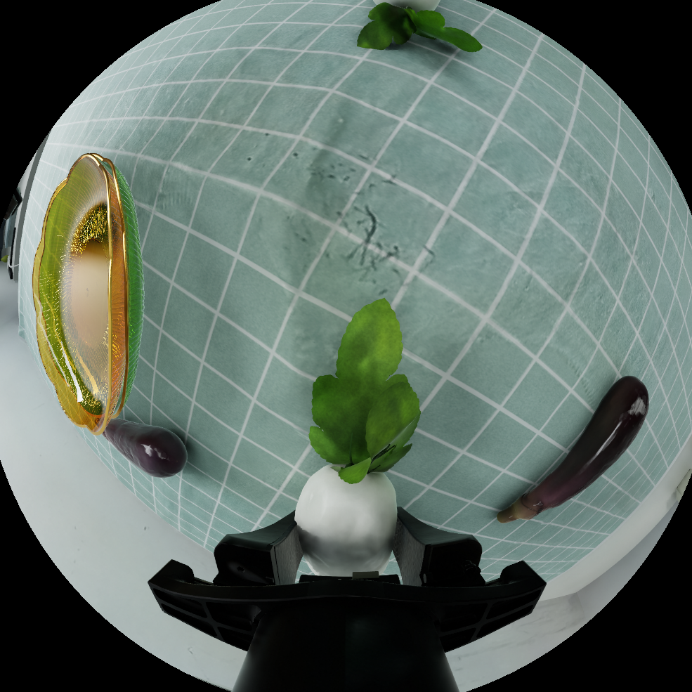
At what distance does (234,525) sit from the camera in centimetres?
21.8

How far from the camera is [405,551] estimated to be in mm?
91

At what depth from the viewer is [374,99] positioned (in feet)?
0.319

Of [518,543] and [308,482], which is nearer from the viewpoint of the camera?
[308,482]

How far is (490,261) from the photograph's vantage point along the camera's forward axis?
0.115 metres

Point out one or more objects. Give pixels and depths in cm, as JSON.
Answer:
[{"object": "dark purple eggplant", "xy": [614, 418], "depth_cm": 10.0}, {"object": "amber yellow plate", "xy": [89, 365], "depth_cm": 16.1}, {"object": "white radish", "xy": [369, 421], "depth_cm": 8.0}, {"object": "green plate", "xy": [133, 296], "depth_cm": 11.5}]

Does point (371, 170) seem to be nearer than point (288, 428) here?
Yes

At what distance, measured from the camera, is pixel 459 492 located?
0.531 feet

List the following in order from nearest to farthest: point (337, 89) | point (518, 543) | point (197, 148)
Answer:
point (337, 89), point (197, 148), point (518, 543)

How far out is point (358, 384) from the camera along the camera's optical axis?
0.101 meters

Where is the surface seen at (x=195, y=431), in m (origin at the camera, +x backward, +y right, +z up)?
(-0.179, -0.127, -0.072)

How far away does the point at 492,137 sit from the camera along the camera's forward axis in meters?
0.094

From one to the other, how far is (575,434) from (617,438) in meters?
0.042

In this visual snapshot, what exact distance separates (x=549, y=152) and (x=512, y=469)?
0.228m

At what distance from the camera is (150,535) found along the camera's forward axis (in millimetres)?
233

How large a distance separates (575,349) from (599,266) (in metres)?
0.060

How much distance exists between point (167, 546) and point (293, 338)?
16.50 inches

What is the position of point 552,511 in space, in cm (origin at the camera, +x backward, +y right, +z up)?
(-16.0, 21.5, -17.3)
